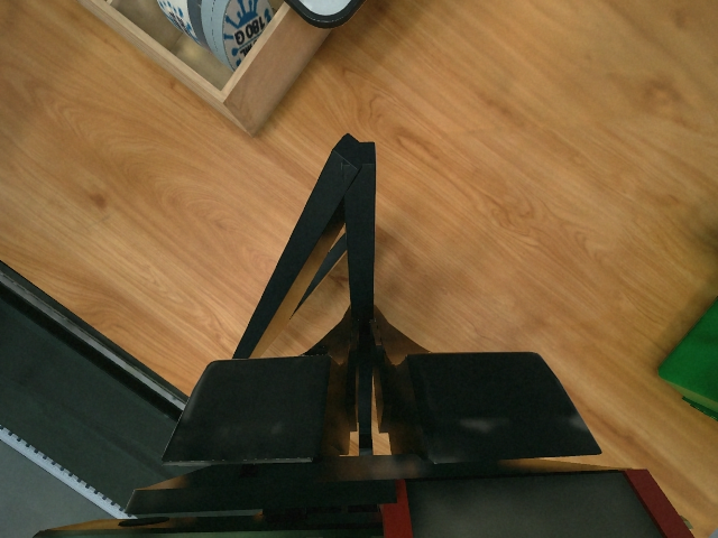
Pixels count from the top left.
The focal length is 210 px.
Operator: How far from the camera would you say the surface at 444,160 is? Answer in m. Roughly is fine.
Robot: Around 0.22 meters.
Operator: Calculate the distance from the surface at 623,309 to the surface at 444,160. Answer in m. Roughly is fine.
Robot: Around 0.25 meters, point to point.
Operator: closest to cam between the surface at 302,3 and the surface at 256,184?
Robot: the surface at 302,3
Operator: Estimate, in the real 3D scene, the distance from the surface at 256,184 to the surface at 302,3. Answer in m. Roughly is fine.
Robot: About 0.14 meters, straight-line.
